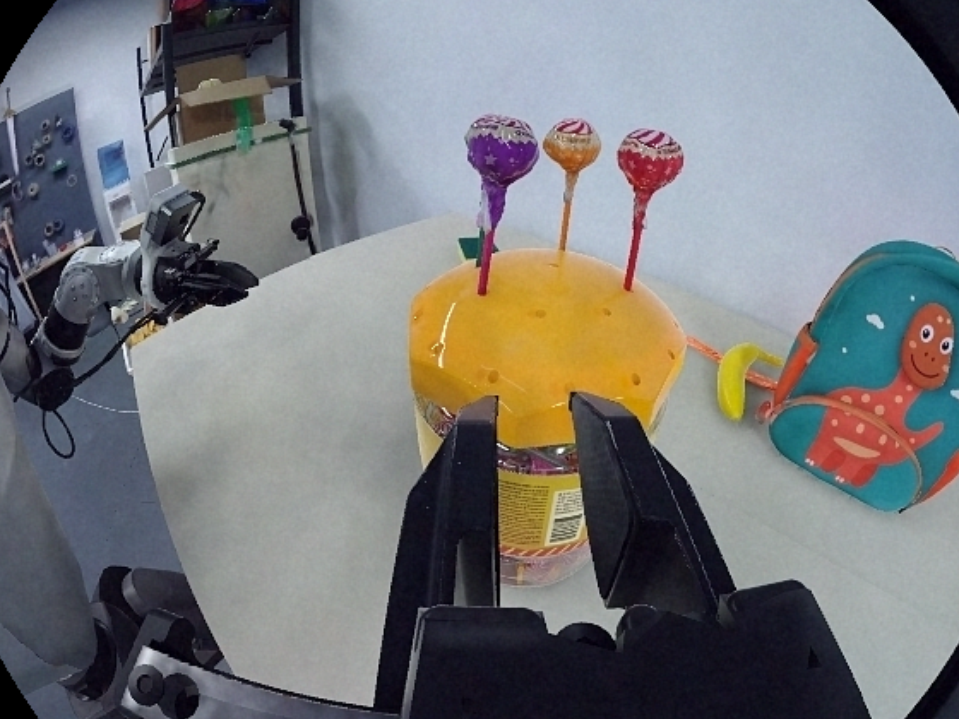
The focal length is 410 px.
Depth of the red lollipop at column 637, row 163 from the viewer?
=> ~147 millimetres
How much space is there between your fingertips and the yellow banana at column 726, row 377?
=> ~426 millimetres
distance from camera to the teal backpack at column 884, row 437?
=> ~301 millimetres
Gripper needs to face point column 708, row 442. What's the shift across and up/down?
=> Right 210 millimetres and down 215 millimetres
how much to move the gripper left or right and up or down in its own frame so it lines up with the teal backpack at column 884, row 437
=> Right 373 millimetres and down 149 millimetres
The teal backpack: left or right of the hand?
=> Right
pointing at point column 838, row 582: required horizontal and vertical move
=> Right 296 millimetres and down 248 millimetres
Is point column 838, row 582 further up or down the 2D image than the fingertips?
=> Down
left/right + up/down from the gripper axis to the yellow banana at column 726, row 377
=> Right 257 millimetres and down 174 millimetres
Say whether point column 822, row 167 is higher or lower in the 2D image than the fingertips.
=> Higher
